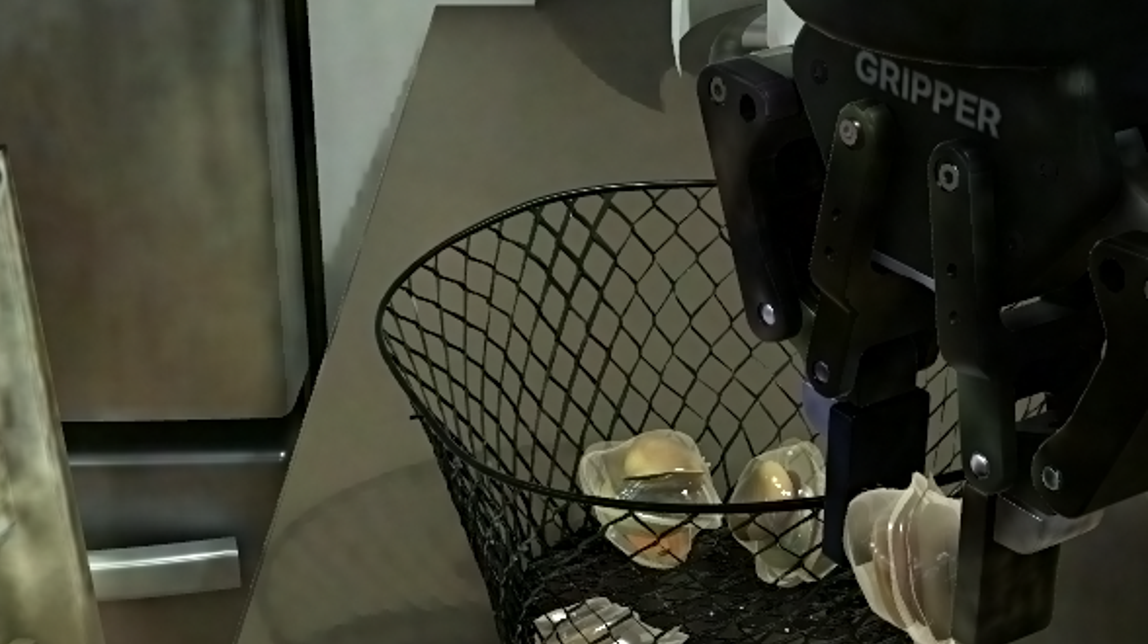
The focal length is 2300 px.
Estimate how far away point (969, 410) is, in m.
0.432
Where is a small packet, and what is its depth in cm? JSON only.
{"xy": [877, 535], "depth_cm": 45.9}
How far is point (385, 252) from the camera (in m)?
0.940
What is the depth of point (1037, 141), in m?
0.400
